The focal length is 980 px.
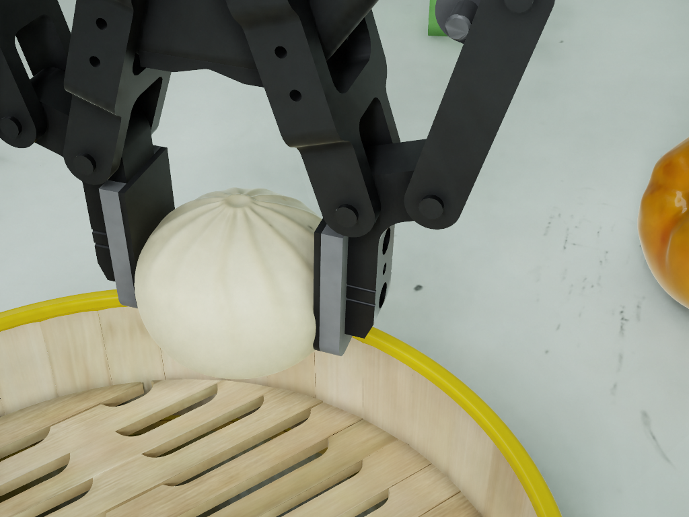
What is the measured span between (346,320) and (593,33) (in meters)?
0.450

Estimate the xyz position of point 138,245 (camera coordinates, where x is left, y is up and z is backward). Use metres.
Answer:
(0.050, 0.003, -0.237)

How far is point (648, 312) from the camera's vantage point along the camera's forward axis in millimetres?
405

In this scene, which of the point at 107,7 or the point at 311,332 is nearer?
the point at 107,7

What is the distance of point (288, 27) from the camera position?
18.0 cm

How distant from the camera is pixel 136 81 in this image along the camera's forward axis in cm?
20.9

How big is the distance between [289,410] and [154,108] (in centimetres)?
12.6

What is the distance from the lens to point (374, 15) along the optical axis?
644 millimetres

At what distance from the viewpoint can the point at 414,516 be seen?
28.8 cm

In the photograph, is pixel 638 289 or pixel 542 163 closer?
pixel 638 289

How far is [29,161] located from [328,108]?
13.67 inches

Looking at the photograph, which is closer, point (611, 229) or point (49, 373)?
point (49, 373)

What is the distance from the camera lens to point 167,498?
29.3 cm

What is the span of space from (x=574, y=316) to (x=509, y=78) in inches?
9.48

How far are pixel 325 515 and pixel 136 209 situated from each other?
11.2 centimetres

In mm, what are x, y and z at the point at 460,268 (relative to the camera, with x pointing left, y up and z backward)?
(-51, -5, -427)

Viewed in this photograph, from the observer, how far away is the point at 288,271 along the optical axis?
0.224 metres

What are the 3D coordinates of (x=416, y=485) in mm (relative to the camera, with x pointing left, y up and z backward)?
(-22, -69, -297)

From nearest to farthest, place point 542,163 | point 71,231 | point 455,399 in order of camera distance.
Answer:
point 455,399
point 71,231
point 542,163

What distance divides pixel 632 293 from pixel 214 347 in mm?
244

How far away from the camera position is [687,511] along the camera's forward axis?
0.324 metres

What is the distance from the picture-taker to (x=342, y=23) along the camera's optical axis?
0.605 feet

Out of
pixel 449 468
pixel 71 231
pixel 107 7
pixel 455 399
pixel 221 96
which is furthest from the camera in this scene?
pixel 221 96
